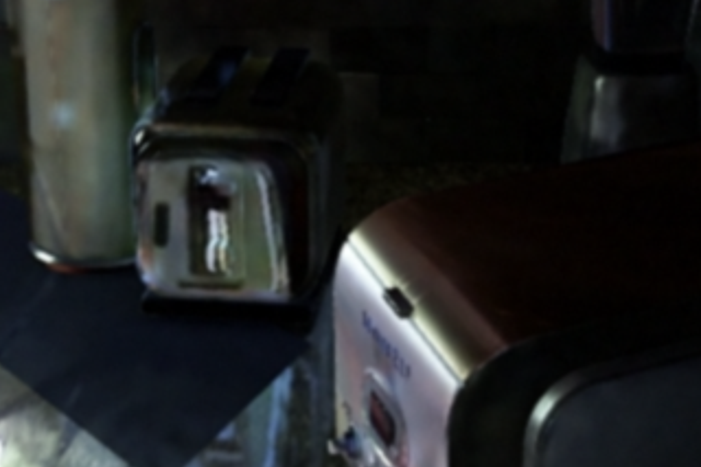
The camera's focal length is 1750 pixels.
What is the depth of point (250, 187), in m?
1.432
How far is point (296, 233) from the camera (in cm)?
144.7
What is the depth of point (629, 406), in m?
0.688
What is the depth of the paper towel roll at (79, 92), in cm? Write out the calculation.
True size ≈ 11.1 cm
Edges: (15, 96), (133, 90)
Apparent size = √((133 − 15)² + (96 − 90)²) = 118 px
Distance = focal length × true size ÷ apparent size = 1750 × 11.1 ÷ 118 = 164.6 cm
